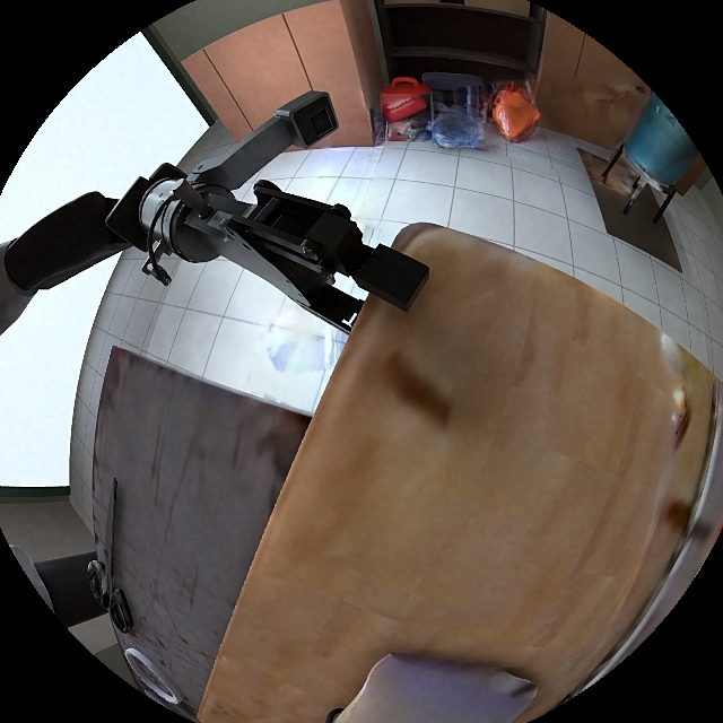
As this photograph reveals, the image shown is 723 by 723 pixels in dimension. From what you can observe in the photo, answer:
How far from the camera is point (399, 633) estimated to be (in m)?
0.076

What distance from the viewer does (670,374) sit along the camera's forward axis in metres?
0.075

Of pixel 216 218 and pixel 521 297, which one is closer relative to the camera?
pixel 521 297

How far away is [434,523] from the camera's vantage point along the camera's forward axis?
8.8 cm

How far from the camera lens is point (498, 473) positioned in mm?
87

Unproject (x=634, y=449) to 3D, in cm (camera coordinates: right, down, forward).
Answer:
(12.2, 3.9, 7.4)

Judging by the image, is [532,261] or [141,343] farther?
[141,343]

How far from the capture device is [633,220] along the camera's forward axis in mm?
874

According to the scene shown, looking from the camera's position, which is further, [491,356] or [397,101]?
[397,101]

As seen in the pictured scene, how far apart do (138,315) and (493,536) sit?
6.503 ft

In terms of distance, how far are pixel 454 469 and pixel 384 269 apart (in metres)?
0.074

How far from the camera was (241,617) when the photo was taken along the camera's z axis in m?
0.088

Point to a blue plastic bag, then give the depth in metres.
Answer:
(450, 136), 1.081 metres

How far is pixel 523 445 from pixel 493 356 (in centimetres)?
3.7

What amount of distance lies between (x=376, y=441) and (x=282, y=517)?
0.171 feet

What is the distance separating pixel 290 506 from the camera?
9.9 centimetres

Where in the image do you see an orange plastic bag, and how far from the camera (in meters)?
[502,115], 1.046 meters

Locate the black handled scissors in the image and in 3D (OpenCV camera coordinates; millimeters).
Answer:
[111, 515], at (-194, 120, 124)

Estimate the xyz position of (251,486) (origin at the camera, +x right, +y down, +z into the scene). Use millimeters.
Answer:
(-54, 61, 117)

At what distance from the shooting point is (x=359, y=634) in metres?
0.079
